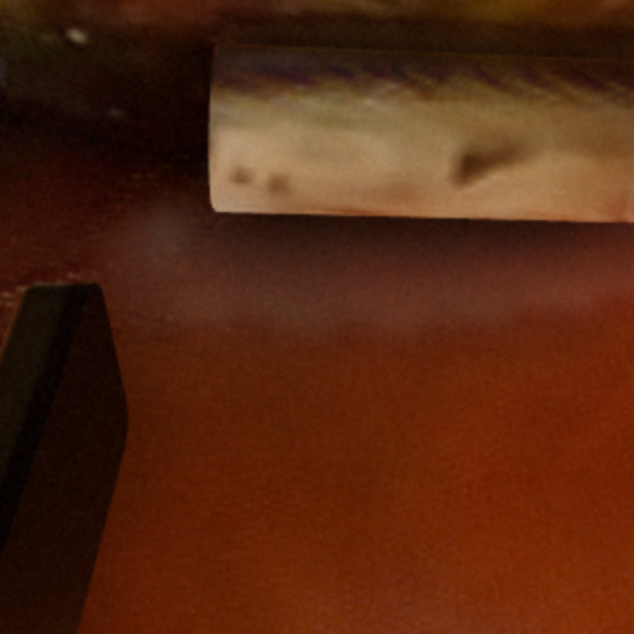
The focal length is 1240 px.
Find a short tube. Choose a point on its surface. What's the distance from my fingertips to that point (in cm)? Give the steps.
Where the fingertips would meet: at (455, 299), depth ~ 13.3 cm
Short tube: at (496, 143), depth ~ 15.8 cm
Ahead = object depth - fingertip depth = 15.8 - 13.3 = 2.5 cm
Right of the fingertips ~ 0.6 cm
Down from the fingertips ~ -1.9 cm
Straight-line distance = sqrt(ahead**2 + right**2 + down**2) = sqrt(2.5**2 + 0.6**2 + (-1.9)**2) = 3.2 cm
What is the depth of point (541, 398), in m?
0.175
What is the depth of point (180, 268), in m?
0.179
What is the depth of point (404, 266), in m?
0.185
